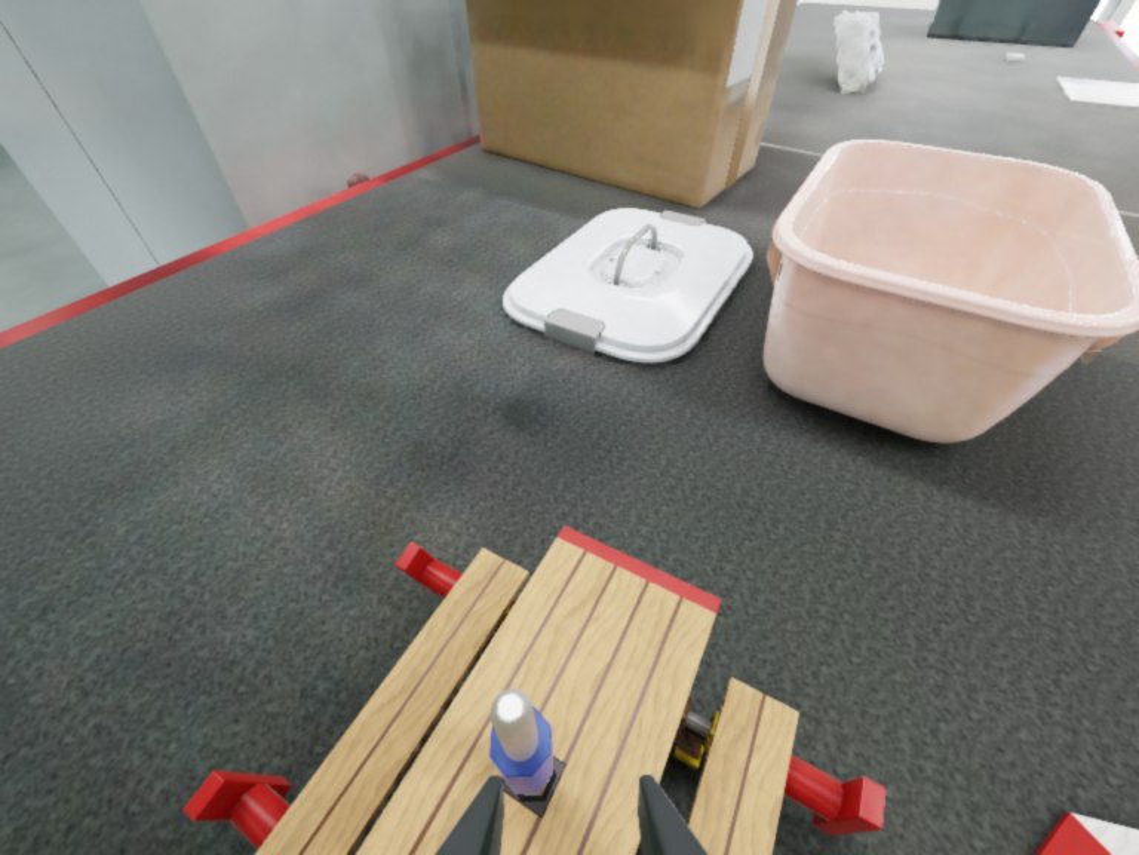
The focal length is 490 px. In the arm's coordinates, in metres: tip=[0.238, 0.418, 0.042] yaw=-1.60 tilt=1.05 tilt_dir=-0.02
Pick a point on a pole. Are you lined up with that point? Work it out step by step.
Pole: pixel (533, 762)
Going straight down, the gripper lands at: (570, 835)
Offset right in the image ≈ -0.009 m
Offset up in the image ≈ 0.011 m
Image right, in the arm's axes = (cos(yaw), sin(yaw)) = (cos(-1.60), sin(-1.60)) = (-0.029, -1.000)
Image up, in the arm's axes = (-sin(yaw), cos(yaw)) = (1.000, -0.029)
Move = offset right · image right + offset up · image up = -0.009 · (-0.029, -1.000) + 0.011 · (1.000, -0.029) = (0.011, 0.009) m
New position = tip + move = (0.238, 0.418) + (0.011, 0.009) = (0.249, 0.427) m
Length of the move = √(0.011² + 0.009²) = 0.014 m
Lined up (within 0.02 m)? 0.014 < 0.02, so yes
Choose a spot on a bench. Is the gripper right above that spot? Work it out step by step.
Bench: pixel (728, 793)
Going straight down, the gripper lands at: (570, 835)
Offset right in the image ≈ 0.065 m
Offset up in the image ≈ 0.017 m
Image right, in the arm's axes = (cos(yaw), sin(yaw)) = (cos(-1.60), sin(-1.60)) = (-0.029, -1.000)
Image up, in the arm's axes = (-sin(yaw), cos(yaw)) = (1.000, -0.029)
Move = offset right · image right + offset up · image up = 0.065 · (-0.029, -1.000) + 0.017 · (1.000, -0.029) = (0.015, -0.065) m
New position = tip + move = (0.238, 0.418) + (0.015, -0.065) = (0.253, 0.353) m
Length of the move = √(0.015² + (-0.065)²) = 0.067 m
Lined up (within 0.02 m)? 0.067 ≥ 0.02, so no
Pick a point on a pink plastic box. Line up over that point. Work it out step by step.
Pink plastic box: pixel (915, 303)
Going straight down, the gripper lands at: (570, 835)
Offset right in the image ≈ 0.227 m
Offset up in the image ≈ 0.269 m
Image right, in the arm's axes = (cos(yaw), sin(yaw)) = (cos(-1.60), sin(-1.60)) = (-0.029, -1.000)
Image up, in the arm's axes = (-sin(yaw), cos(yaw)) = (1.000, -0.029)
Move = offset right · image right + offset up · image up = 0.227 · (-0.029, -1.000) + 0.269 · (1.000, -0.029) = (0.262, -0.235) m
New position = tip + move = (0.238, 0.418) + (0.262, -0.235) = (0.500, 0.183) m
Length of the move = √(0.262² + (-0.235)²) = 0.352 m
Lined up before the move (within 0.02 m)? 0.352 ≥ 0.02, so no
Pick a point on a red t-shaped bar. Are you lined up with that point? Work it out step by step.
Red t-shaped bar: pixel (819, 793)
Going straight down, the gripper lands at: (570, 835)
Offset right in the image ≈ 0.105 m
Offset up in the image ≈ 0.018 m
Image right, in the arm's axes = (cos(yaw), sin(yaw)) = (cos(-1.60), sin(-1.60)) = (-0.029, -1.000)
Image up, in the arm's axes = (-sin(yaw), cos(yaw)) = (1.000, -0.029)
Move = offset right · image right + offset up · image up = 0.105 · (-0.029, -1.000) + 0.018 · (1.000, -0.029) = (0.015, -0.106) m
New position = tip + move = (0.238, 0.418) + (0.015, -0.106) = (0.253, 0.312) m
Length of the move = √(0.015² + (-0.106)²) = 0.107 m
Lined up (within 0.02 m)? 0.107 ≥ 0.02, so no
